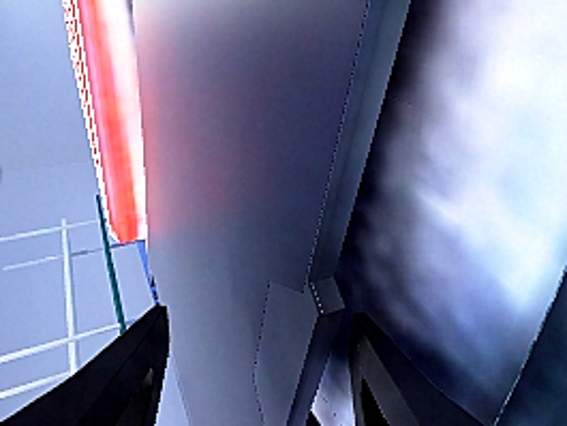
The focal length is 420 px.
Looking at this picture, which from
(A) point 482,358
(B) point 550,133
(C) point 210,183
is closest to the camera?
(B) point 550,133

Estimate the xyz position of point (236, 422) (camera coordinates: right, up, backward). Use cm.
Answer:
(-1.8, -7.5, -16.0)

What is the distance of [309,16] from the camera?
0.204ft

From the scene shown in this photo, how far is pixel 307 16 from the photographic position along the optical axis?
0.063 meters

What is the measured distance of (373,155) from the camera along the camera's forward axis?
3.62 inches

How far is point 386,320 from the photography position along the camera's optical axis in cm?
10.2

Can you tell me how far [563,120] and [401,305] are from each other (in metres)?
0.053

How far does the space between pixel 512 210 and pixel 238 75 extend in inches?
2.43

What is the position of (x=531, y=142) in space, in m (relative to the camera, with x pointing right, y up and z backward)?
(0.036, 0.011, -0.061)

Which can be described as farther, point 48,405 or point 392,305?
point 392,305

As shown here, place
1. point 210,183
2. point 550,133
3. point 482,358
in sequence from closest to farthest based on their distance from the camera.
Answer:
point 550,133 < point 482,358 < point 210,183

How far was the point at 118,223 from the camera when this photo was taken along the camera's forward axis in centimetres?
30.4

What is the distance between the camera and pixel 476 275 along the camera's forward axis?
0.076 metres

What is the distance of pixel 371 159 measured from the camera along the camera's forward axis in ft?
0.305

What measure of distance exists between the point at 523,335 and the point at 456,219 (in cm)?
2.1

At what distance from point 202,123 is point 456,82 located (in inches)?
3.20

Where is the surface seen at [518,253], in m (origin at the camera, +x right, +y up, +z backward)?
(0.036, -0.006, -0.067)

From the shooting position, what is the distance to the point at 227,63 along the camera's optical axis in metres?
0.098

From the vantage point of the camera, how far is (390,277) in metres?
0.097

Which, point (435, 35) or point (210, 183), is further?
point (210, 183)

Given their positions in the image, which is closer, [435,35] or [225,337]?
[435,35]

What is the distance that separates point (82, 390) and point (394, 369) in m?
0.054
